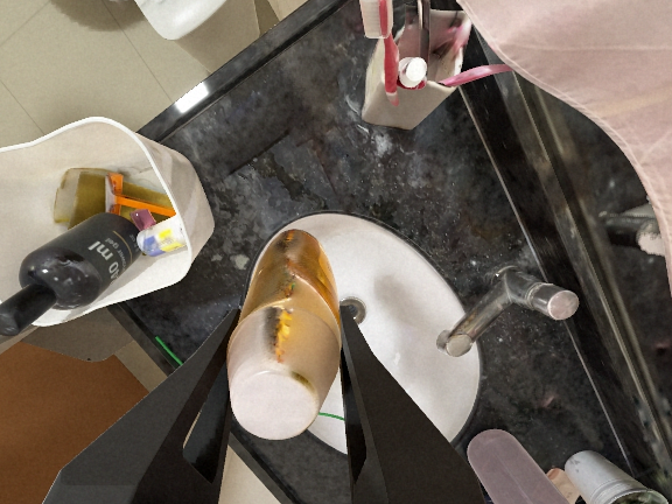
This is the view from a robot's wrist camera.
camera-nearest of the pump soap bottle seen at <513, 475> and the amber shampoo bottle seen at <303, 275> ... The amber shampoo bottle.
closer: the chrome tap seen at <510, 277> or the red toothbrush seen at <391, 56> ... The red toothbrush.
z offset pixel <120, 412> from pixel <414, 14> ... 908 mm.
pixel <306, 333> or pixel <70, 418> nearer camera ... Pixel <306, 333>.
